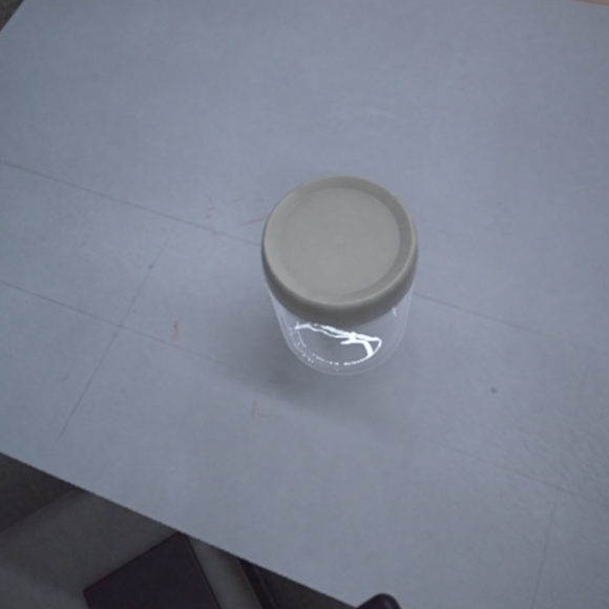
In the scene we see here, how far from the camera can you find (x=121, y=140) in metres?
0.489

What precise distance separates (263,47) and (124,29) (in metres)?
0.132

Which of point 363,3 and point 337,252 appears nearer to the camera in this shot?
point 337,252

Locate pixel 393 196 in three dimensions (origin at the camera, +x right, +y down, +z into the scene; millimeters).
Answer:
(46, -56, 316)

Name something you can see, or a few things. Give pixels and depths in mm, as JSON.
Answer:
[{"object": "cream white jar lid", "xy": [362, 257], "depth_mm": 306}, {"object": "clear jar", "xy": [384, 335], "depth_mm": 341}]

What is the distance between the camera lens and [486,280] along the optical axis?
41.2cm

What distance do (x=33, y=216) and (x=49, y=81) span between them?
0.458 feet

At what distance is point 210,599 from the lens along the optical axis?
77.0cm

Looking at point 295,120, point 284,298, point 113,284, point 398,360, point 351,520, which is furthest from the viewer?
point 295,120

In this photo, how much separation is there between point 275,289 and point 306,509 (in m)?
0.141

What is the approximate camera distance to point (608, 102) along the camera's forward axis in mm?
464

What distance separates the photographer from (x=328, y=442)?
1.236 feet

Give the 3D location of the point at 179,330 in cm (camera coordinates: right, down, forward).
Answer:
(-8.6, 1.8, 41.6)

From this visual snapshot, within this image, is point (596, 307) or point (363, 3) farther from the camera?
point (363, 3)

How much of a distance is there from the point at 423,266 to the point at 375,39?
0.716ft

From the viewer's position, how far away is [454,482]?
36.1 cm

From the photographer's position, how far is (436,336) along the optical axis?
1.309 ft

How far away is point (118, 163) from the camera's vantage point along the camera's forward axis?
47.9 cm
